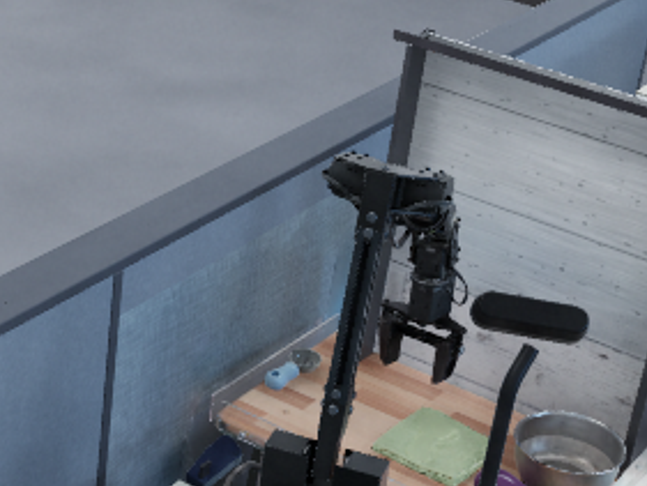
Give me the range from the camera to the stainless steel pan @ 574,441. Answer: About 1.84 m from the camera.
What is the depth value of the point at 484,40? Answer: The point at 484,40 sits about 2.35 m away.
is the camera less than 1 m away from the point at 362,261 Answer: Nope.
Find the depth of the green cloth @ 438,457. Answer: About 1.80 m from the camera.
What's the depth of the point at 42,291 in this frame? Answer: It's about 1.56 m away.
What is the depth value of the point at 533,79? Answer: Approximately 1.72 m.
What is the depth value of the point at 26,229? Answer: 3.31 m or so.
